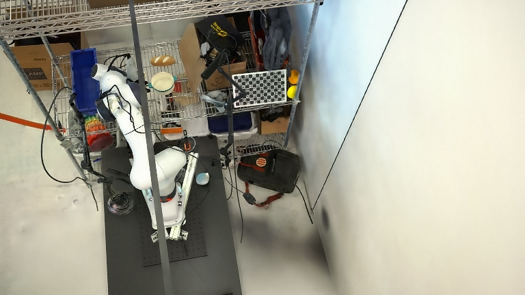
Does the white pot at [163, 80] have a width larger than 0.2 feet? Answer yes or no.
Yes.
